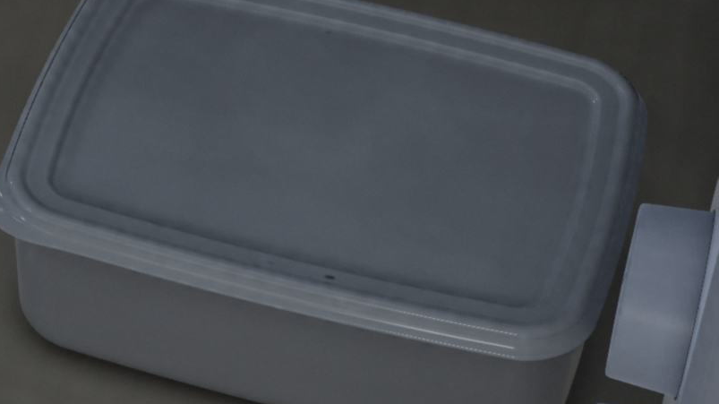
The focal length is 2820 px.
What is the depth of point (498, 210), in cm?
86.9
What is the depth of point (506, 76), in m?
0.912
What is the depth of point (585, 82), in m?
0.907
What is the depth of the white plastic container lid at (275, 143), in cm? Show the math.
True span ≈ 19.1 cm
Edges: (35, 85), (627, 228)
Apparent span = √((627 - 35)² + (228 - 85)²) = 609 px
Distance from the camera = focal length · true span / apparent span = 2820 · 19.1 / 609 = 88.4 cm
